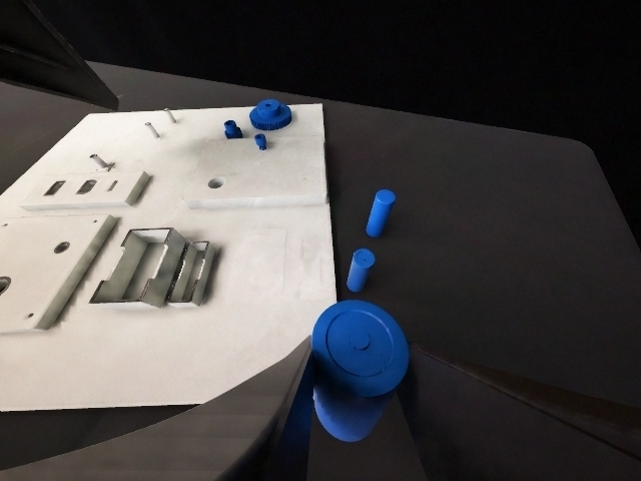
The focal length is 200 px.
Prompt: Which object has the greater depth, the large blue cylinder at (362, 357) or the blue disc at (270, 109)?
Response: The blue disc

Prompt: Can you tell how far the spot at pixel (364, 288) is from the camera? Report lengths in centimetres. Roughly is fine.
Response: 18 cm

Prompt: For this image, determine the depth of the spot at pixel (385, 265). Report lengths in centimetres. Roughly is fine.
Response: 19 cm

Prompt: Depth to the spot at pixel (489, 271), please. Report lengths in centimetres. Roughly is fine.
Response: 18 cm

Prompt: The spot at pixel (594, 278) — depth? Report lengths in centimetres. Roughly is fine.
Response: 18 cm

